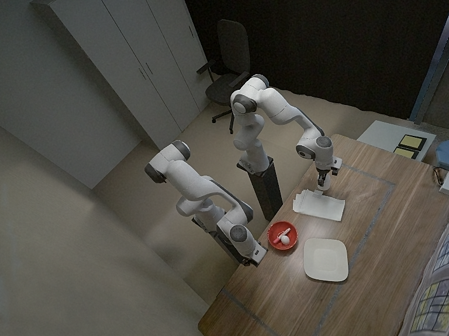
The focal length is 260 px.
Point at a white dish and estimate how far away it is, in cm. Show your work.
Position in the image: (324, 268)
Edge pixels: (304, 259), (347, 259)
Apparent size = 347 − 304 = 43 px
Real size ≈ 21.1 cm
Distance from the camera = focal length × real size / apparent size = 260 × 21.1 / 43 = 127.6 cm
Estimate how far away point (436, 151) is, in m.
2.052
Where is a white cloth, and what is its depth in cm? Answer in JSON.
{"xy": [311, 202], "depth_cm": 155.3}
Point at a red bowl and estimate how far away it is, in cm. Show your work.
Position in the image: (282, 226)
Edge pixels: (267, 235), (297, 235)
Apparent size = 297 − 267 = 30 px
Real size ≈ 16.6 cm
Distance from the camera = focal length × real size / apparent size = 260 × 16.6 / 30 = 143.9 cm
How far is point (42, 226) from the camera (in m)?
1.016
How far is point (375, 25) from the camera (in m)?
2.170
